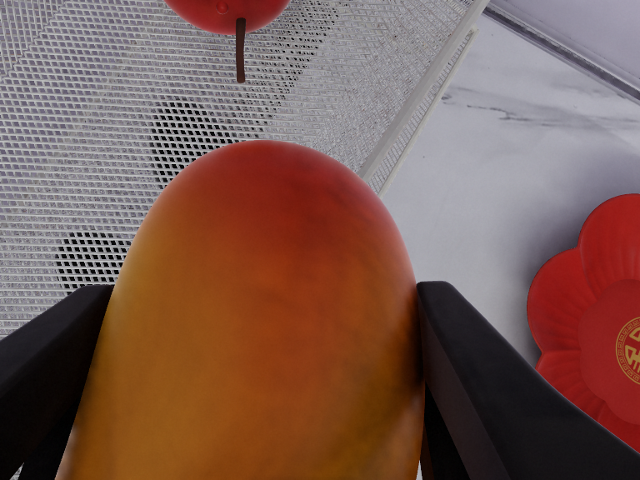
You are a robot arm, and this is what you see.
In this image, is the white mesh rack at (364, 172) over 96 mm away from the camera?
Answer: yep
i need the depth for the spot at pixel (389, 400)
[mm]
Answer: 67 mm
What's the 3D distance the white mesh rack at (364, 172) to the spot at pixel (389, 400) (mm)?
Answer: 91 mm
